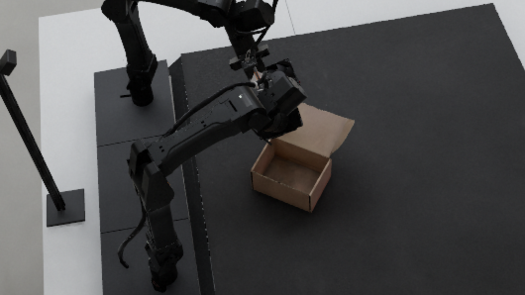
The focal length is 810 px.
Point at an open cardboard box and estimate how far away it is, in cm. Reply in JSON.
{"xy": [312, 146], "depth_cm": 212.9}
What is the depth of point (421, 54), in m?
2.43
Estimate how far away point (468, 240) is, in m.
2.05
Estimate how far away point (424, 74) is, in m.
2.38
